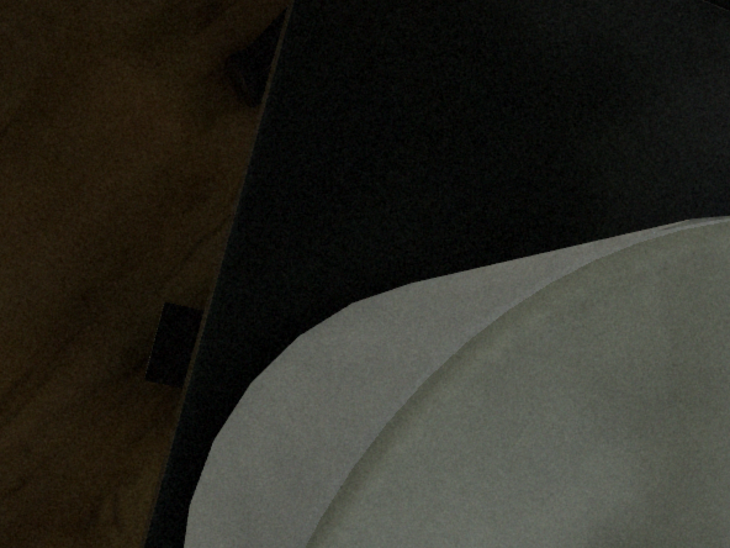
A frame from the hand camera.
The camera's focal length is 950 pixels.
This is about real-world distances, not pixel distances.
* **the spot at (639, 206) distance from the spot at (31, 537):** 79.8 cm
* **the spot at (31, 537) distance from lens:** 87.7 cm
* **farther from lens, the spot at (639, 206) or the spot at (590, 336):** the spot at (639, 206)
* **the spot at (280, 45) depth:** 19.9 cm
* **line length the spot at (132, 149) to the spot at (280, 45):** 74.6 cm
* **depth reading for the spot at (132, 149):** 91.5 cm
